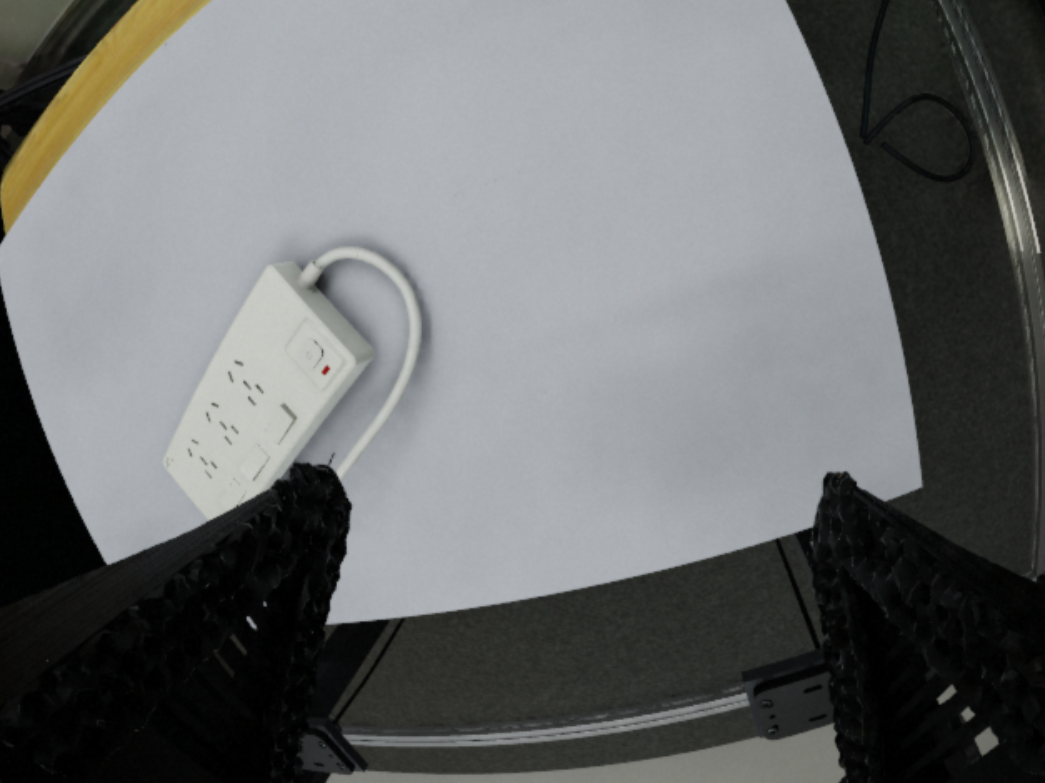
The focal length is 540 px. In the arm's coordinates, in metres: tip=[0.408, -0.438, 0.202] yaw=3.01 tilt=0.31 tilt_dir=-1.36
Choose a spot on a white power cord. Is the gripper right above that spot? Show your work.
White power cord: pixel (400, 384)
Going straight down, the gripper lands at: (622, 321)
Error right in the picture ≈ -0.124 m
Error up in the picture ≈ -0.038 m
Picture right, in the arm's axes = (cos(yaw), sin(yaw)) = (cos(3.01), sin(3.01)) = (-0.991, 0.131)
Picture up, in the arm's axes = (-sin(yaw), cos(yaw)) = (-0.131, -0.991)
Move = error right × picture right + error up × picture up = -0.124 × (-0.991, 0.131) + (-0.038) × (-0.131, -0.991) = (0.128, 0.021) m
New position = tip + move = (0.408, -0.438) + (0.128, 0.021) = (0.536, -0.417) m
Length of the move = √(0.128² + 0.021²) = 0.130 m
Lined up (within 0.02 m)? 0.130 ≥ 0.02, so no
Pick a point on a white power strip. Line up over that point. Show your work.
White power strip: pixel (260, 432)
Going straight down, the gripper lands at: (622, 321)
Error right in the picture ≈ -0.232 m
Error up in the picture ≈ -0.077 m
Picture right, in the arm's axes = (cos(yaw), sin(yaw)) = (cos(3.01), sin(3.01)) = (-0.991, 0.131)
Picture up, in the arm's axes = (-sin(yaw), cos(yaw)) = (-0.131, -0.991)
Move = error right × picture right + error up × picture up = -0.232 × (-0.991, 0.131) + (-0.077) × (-0.131, -0.991) = (0.240, 0.046) m
New position = tip + move = (0.408, -0.438) + (0.240, 0.046) = (0.648, -0.392) m
Length of the move = √(0.240² + 0.046²) = 0.244 m
Already lined up (within 0.02 m)? 0.244 ≥ 0.02, so no
